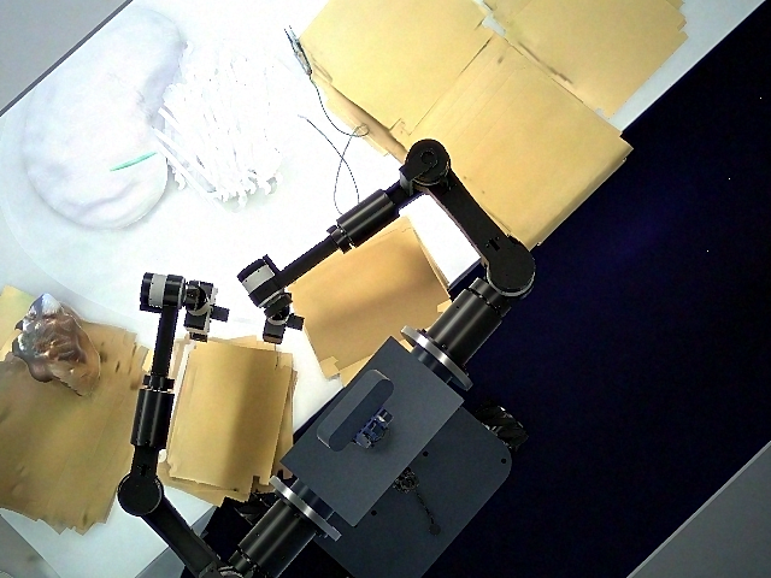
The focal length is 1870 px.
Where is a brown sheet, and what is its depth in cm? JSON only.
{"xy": [237, 425], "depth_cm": 395.2}
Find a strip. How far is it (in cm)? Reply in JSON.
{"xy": [251, 148], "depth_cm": 396.5}
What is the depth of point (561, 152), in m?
4.034
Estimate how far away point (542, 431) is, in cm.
477.5
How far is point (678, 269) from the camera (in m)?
4.834
